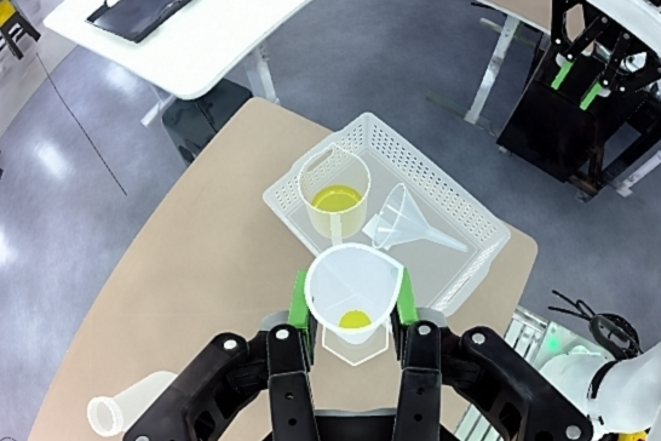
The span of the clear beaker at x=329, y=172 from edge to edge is 4 inches.
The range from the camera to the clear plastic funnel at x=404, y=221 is 17 inches.
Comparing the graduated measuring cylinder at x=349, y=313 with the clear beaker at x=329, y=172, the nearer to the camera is the graduated measuring cylinder.
